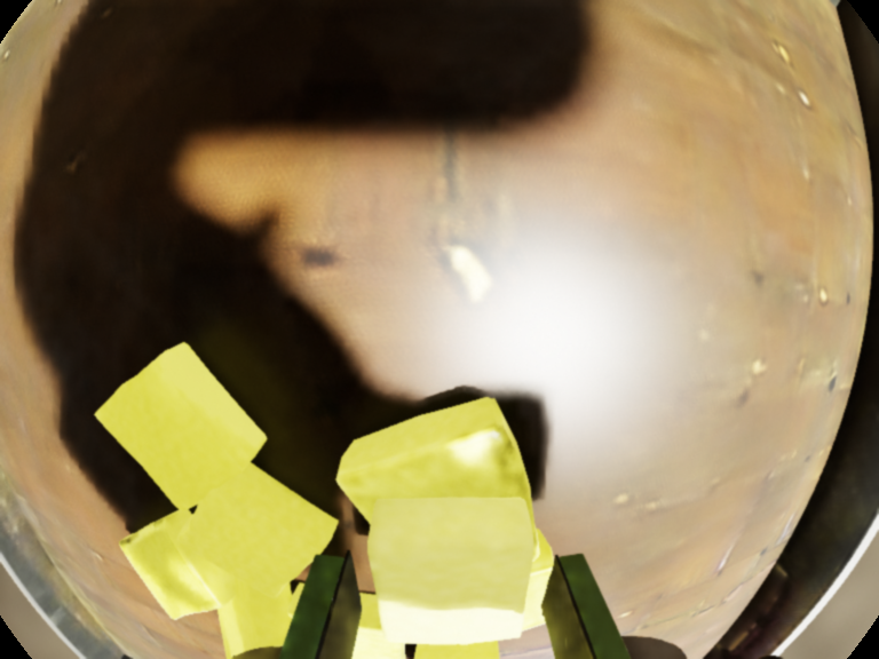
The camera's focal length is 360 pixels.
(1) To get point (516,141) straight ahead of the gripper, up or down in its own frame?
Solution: up
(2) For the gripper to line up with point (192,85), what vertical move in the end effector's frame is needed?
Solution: 135 mm up
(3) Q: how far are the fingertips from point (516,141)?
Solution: ~111 mm
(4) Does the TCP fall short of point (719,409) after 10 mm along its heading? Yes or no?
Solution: yes
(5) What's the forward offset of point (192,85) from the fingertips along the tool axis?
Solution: ~25 mm
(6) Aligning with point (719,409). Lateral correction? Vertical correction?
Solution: 96 mm to the right / 28 mm up
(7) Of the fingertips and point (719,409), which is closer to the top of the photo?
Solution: point (719,409)
